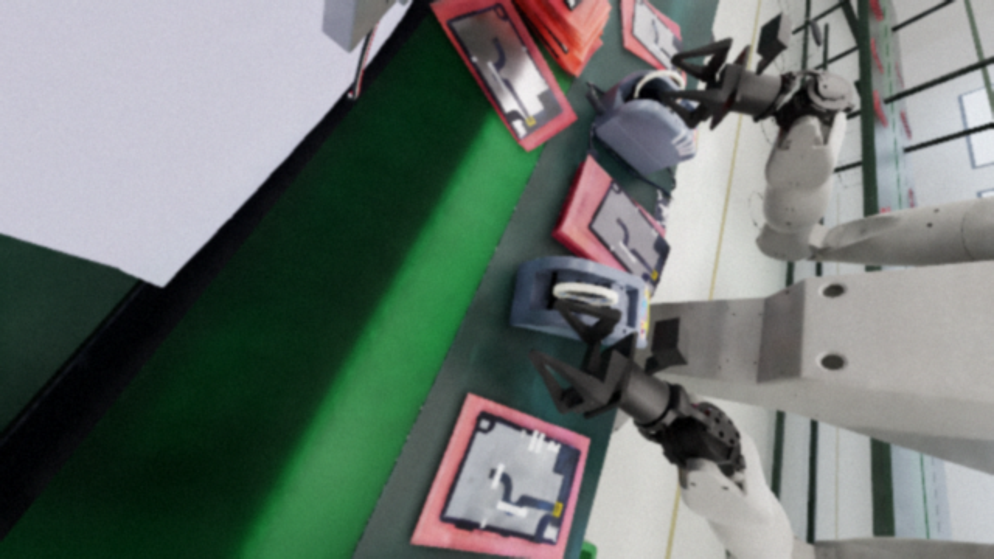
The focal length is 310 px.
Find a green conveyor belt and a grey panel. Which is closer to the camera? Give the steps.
Green conveyor belt: at (348, 309), depth ≈ 41.8 cm
Grey panel: at (622, 227), depth ≈ 66.4 cm
Depths: 41.8 < 66.4
Closer to the camera: green conveyor belt
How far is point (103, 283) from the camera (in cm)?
30.9
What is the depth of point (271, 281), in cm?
37.8
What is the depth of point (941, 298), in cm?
40.6
